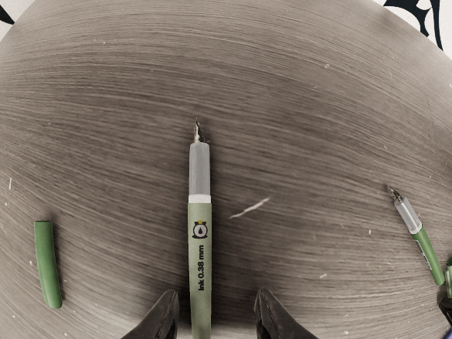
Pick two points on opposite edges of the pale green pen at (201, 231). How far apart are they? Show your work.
True size: about 1.1 cm
Opposite edges: (188, 231), (211, 231)
Size in pixels = 211 - 188 = 23 px
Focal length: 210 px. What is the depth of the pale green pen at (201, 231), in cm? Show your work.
Depth = focal length * true size / size in pixels = 210 * 1.1 / 23 = 10.0 cm
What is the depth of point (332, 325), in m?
0.09
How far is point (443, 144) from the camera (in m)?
0.11
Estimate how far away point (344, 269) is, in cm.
9.6
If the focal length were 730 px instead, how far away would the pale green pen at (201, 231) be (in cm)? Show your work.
Depth = focal length * true size / size in pixels = 730 * 1.1 / 23 = 34.9 cm
